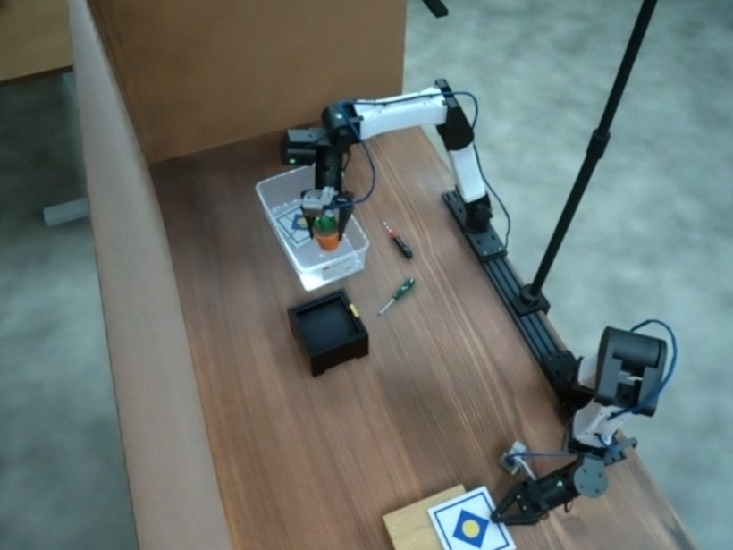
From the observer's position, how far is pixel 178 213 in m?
1.77

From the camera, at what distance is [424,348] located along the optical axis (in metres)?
1.53

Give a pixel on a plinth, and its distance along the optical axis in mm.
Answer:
(326, 330), 1487 mm

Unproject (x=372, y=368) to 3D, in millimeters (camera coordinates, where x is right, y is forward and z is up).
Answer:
(13, 1504, -210)

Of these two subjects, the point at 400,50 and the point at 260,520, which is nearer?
the point at 260,520

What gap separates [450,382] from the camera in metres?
1.48

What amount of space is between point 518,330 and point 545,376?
134 millimetres

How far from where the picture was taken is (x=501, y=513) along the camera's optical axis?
1.26 meters

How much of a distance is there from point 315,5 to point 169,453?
4.072 ft

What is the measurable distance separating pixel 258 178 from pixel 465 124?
0.71 meters

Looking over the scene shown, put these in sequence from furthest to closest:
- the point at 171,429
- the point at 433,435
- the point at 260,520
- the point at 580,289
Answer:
the point at 580,289 > the point at 433,435 > the point at 260,520 > the point at 171,429

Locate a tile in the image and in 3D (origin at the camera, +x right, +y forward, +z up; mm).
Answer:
(463, 526), at (177, 1228, -457)

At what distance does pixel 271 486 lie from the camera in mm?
1350

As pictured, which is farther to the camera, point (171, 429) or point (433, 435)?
point (433, 435)

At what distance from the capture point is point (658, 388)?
1007mm

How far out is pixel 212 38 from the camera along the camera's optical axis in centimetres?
165.4

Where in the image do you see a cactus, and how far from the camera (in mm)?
[326, 240], 1379 mm

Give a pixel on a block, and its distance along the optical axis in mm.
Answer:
(404,524), 1236 mm

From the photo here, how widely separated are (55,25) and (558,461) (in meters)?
2.12

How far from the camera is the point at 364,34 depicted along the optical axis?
5.955 feet

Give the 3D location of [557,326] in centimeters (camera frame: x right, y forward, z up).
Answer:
(69.3, 243.1, -18.8)
